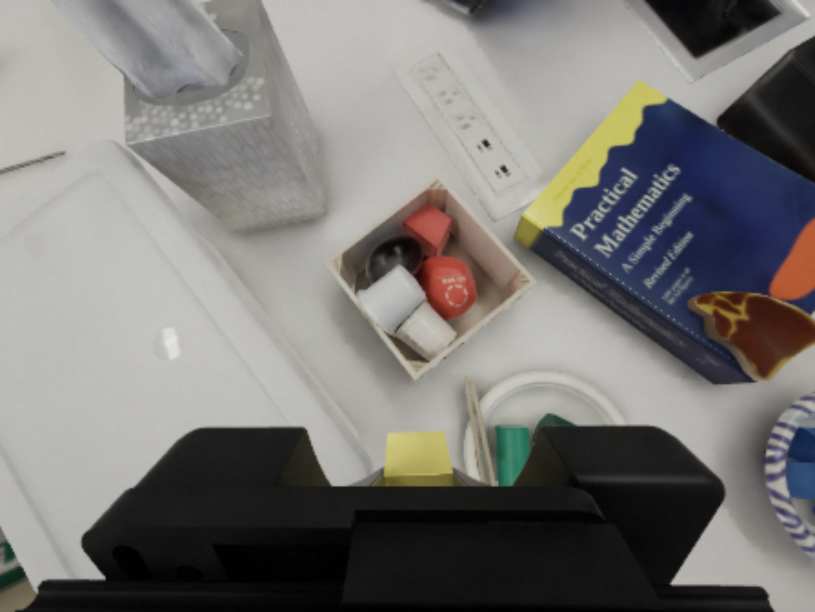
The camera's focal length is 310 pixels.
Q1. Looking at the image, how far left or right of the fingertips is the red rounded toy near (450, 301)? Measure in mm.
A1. 32 right

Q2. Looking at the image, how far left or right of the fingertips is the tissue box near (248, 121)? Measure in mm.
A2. 119 left

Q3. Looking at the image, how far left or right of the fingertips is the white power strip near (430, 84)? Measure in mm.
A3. 18 right

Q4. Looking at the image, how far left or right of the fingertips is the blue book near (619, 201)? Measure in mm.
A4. 188 right

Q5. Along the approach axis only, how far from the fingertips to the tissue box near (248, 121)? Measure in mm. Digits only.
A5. 151

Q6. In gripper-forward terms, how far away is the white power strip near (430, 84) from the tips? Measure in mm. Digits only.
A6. 348

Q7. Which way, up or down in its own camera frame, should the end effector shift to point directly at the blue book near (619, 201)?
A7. up

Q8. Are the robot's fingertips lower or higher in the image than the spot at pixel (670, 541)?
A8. higher

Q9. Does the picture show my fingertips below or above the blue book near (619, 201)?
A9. below

